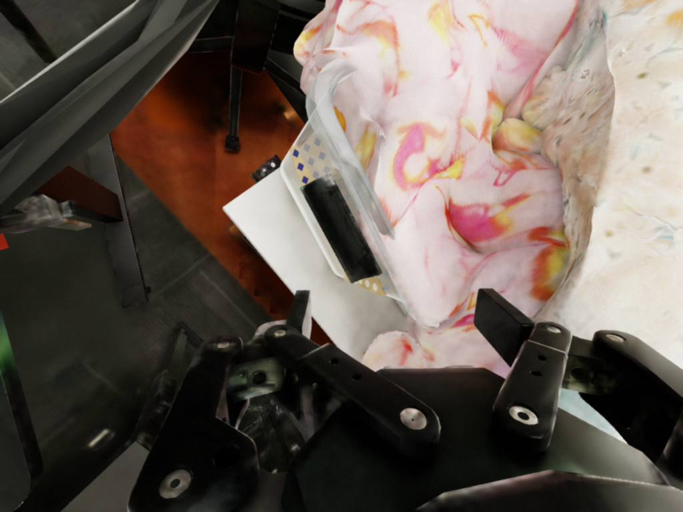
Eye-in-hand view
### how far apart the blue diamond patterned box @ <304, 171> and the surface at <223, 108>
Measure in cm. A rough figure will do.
Roughly 93 centimeters.

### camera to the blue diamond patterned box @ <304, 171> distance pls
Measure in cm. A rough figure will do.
Roughly 39 centimeters.

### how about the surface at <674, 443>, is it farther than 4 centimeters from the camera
Yes.

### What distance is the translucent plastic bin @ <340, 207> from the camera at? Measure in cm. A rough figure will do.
Roughly 31 centimeters.

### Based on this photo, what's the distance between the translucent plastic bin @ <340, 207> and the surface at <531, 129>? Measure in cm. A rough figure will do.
Roughly 18 centimeters.

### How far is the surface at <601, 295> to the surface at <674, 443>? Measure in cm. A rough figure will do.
Roughly 11 centimeters.

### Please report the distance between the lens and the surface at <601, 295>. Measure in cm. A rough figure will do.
Roughly 16 centimeters.

